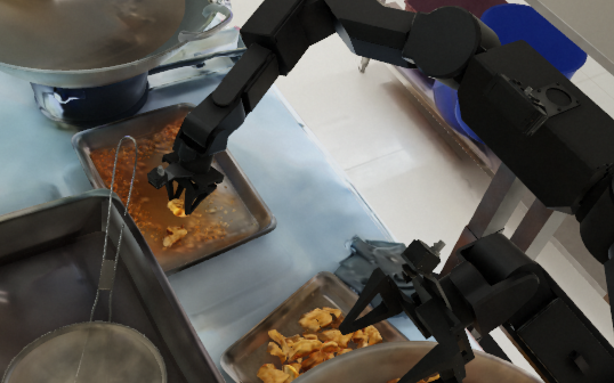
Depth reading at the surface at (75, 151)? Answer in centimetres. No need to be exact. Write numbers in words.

one hundred thirty-five centimetres

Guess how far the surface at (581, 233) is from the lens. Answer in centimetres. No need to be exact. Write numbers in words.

ninety centimetres

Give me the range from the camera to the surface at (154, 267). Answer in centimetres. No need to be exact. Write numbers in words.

one hundred fifteen centimetres

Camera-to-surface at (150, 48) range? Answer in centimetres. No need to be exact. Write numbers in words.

one hundred twenty-seven centimetres

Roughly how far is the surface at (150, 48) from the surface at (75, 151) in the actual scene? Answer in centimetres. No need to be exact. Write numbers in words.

twenty-seven centimetres

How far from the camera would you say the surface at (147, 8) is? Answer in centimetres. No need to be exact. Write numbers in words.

one hundred thirty-five centimetres

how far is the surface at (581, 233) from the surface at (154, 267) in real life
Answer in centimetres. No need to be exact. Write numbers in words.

seventy-one centimetres

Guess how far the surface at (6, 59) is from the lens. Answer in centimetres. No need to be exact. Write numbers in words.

one hundred nineteen centimetres

